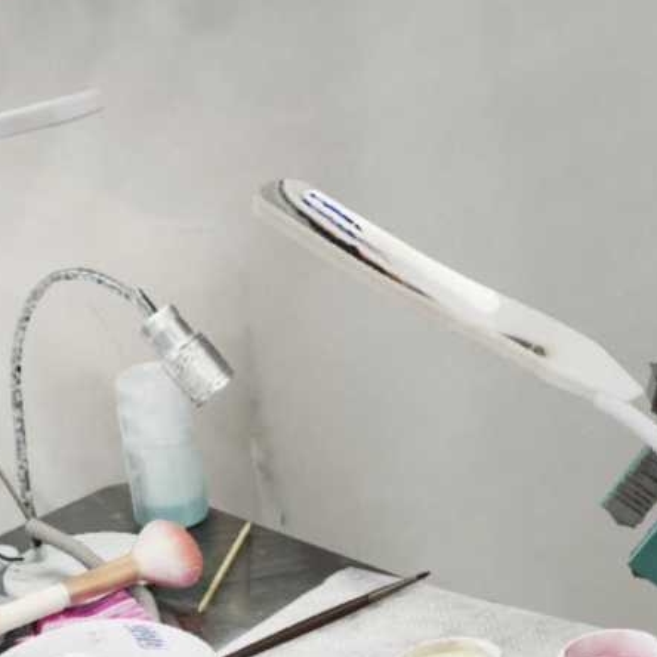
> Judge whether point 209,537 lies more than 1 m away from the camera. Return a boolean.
true
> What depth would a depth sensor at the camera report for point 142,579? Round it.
around 3.1 m
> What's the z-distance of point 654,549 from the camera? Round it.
around 2.8 m
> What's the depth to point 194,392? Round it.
around 3.1 m
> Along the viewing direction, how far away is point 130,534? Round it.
around 3.2 m
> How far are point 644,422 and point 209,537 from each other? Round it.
around 0.7 m
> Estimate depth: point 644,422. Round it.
around 2.6 m
